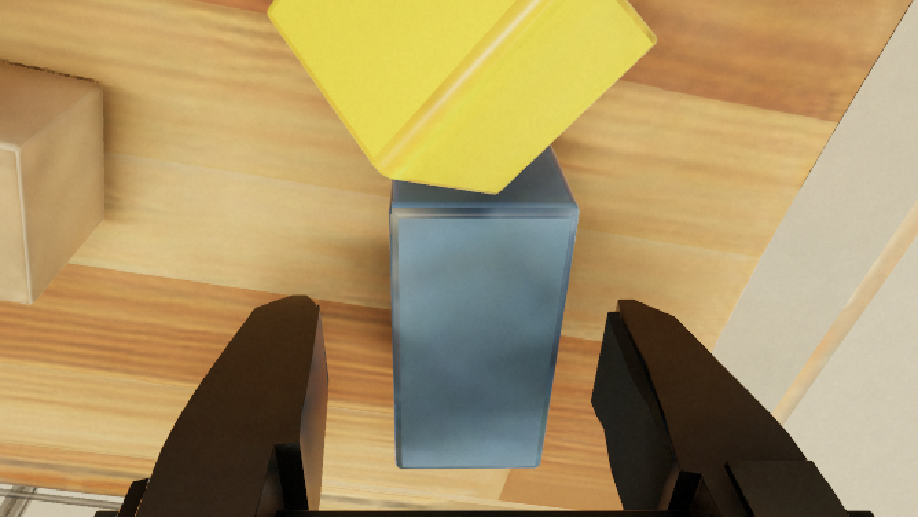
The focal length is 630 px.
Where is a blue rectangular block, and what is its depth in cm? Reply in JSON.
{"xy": [481, 275], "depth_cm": 10.0}
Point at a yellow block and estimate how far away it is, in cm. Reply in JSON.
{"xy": [506, 47], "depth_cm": 6.1}
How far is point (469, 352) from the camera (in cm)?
10.8
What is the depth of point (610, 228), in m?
0.130
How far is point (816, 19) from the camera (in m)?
0.108
